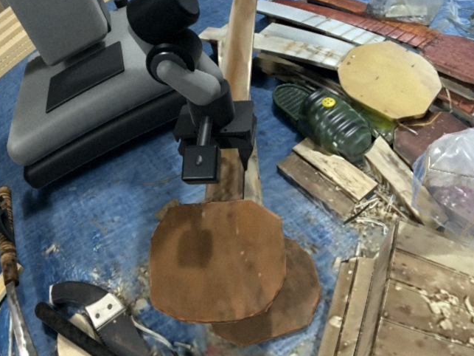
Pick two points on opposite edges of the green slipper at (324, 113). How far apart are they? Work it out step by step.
Real size ≈ 10.3 cm
Opposite edges: (309, 138), (336, 96)
Size in the image = √((336 - 309)² + (138 - 96)²) = 50 px
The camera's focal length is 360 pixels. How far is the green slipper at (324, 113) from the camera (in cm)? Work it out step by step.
Distance = focal length × real size / size in the image = 360 × 10.3 / 50 = 74.2 cm
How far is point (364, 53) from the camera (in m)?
0.699
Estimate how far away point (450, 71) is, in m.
0.670
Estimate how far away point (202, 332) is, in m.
0.563
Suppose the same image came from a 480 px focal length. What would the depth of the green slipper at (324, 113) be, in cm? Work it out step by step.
Distance = focal length × real size / size in the image = 480 × 10.3 / 50 = 98.9 cm
